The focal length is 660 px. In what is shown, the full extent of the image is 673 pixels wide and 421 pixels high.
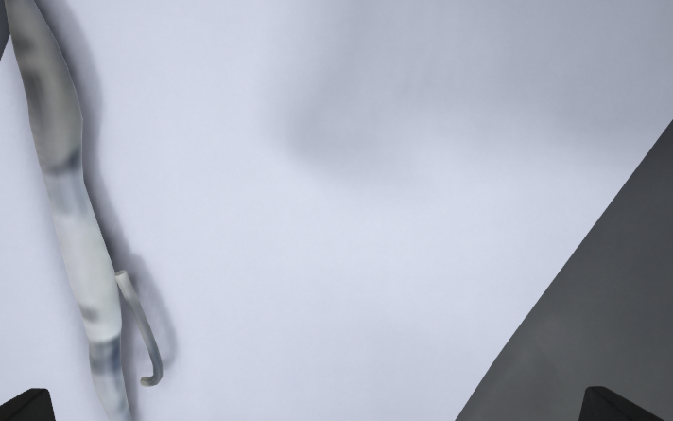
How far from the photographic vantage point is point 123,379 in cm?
19.7

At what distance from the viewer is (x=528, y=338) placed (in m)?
0.218

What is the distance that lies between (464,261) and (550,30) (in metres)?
0.070

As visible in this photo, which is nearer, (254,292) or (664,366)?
(254,292)

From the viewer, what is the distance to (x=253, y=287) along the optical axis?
0.195m

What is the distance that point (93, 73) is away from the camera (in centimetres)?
16.5

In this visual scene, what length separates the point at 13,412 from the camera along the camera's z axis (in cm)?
9.6

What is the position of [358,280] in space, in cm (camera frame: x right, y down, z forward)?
(0.7, 2.1, 19.9)

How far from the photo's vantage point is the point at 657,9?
0.175 m

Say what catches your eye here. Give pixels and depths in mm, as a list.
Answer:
- mottled grey pen (64, 186): 166 mm

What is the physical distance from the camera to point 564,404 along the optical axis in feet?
0.763

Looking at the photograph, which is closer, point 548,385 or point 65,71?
point 65,71

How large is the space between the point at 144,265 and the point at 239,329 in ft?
0.114

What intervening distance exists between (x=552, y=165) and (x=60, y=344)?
0.506 ft

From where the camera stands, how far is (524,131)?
0.607ft

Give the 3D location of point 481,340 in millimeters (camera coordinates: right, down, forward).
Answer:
(47, 42, 214)

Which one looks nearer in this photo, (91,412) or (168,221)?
(168,221)

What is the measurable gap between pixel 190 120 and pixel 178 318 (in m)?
0.061
